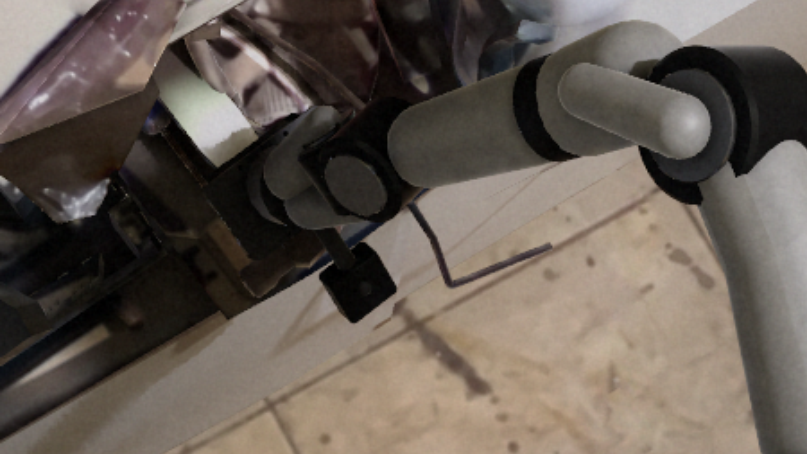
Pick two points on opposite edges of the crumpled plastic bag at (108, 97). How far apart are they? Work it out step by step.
Real size: about 13.7 cm
Opposite edges: (23, 192), (179, 21)
Size in pixels = sqrt((179 - 23)^2 + (192 - 21)^2) = 231 px
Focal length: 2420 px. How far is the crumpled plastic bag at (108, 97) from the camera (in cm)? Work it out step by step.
Depth = focal length * real size / size in pixels = 2420 * 13.7 / 231 = 143.5 cm
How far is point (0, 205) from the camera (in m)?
1.840
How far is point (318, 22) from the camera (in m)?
1.819
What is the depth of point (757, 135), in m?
1.299
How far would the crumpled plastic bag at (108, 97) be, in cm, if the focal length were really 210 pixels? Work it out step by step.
Depth = focal length * real size / size in pixels = 210 * 13.7 / 231 = 12.5 cm
